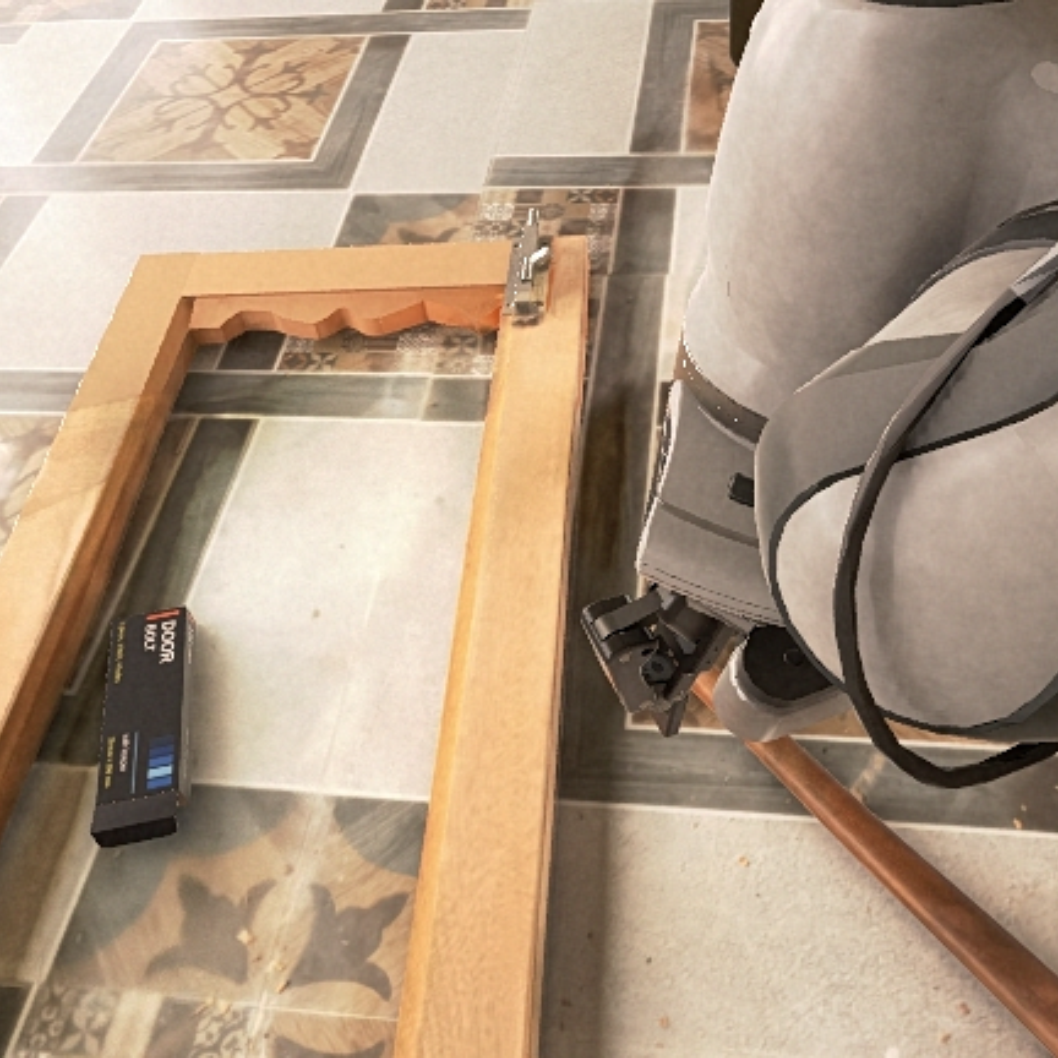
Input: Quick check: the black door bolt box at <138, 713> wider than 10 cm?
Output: no
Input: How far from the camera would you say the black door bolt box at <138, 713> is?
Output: 67.8 cm
